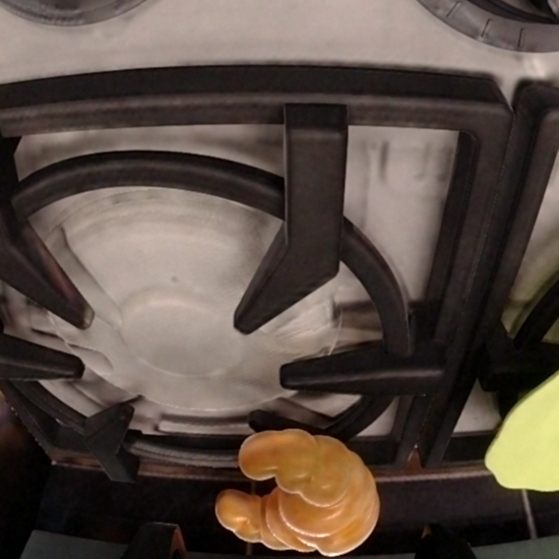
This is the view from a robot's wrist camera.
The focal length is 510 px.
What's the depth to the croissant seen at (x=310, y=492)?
12.4 centimetres
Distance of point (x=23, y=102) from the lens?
8.2 centimetres
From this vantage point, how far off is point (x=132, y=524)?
20.5 centimetres
